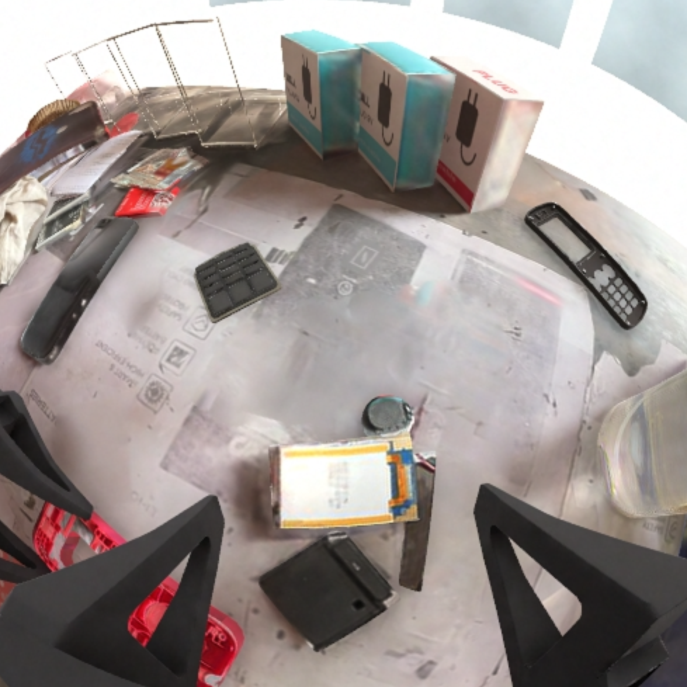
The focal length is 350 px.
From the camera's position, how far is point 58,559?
4.21 inches

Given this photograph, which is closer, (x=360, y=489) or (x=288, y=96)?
(x=360, y=489)

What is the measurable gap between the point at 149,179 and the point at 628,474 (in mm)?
368

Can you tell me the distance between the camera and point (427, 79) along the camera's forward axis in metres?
0.148

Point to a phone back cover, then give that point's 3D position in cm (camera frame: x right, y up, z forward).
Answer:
(41,342), at (-19.5, 0.1, 16.3)

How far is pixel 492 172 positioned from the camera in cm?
18.5

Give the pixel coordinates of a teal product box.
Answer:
[330,69]

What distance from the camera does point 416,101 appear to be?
16.0 cm

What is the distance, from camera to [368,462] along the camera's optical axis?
142mm

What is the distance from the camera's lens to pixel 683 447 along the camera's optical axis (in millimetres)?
88

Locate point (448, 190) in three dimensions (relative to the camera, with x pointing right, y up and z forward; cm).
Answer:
(7.7, 11.1, 22.6)

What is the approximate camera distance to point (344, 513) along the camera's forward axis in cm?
13.3

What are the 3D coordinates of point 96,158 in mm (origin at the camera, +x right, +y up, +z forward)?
(-245, 185, 246)

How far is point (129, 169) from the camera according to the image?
242mm

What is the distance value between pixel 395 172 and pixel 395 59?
0.076 meters

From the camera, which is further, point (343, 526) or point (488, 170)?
point (488, 170)

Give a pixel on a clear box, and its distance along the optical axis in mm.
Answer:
(226, 111), 216 mm

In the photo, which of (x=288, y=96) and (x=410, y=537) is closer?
(x=410, y=537)

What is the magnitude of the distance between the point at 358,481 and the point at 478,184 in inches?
7.32

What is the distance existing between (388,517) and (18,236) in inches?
13.96
